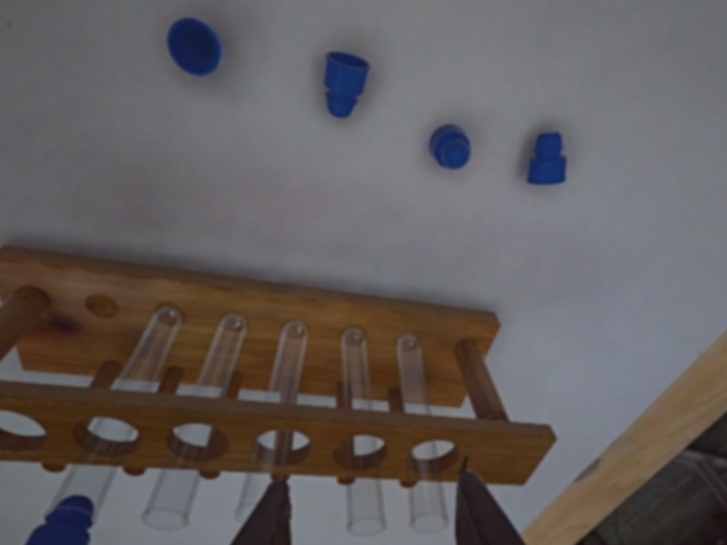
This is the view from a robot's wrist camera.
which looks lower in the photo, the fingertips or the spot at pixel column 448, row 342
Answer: the fingertips
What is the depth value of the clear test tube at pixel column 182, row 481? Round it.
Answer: 14 cm
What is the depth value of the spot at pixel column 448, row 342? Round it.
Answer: 23 cm
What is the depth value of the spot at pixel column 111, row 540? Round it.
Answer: 33 cm
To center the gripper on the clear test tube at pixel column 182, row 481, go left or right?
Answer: left
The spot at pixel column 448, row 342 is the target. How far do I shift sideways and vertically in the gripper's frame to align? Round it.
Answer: right 4 cm, down 5 cm
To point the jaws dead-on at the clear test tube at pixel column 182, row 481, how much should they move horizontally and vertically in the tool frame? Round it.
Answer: left 6 cm, down 3 cm
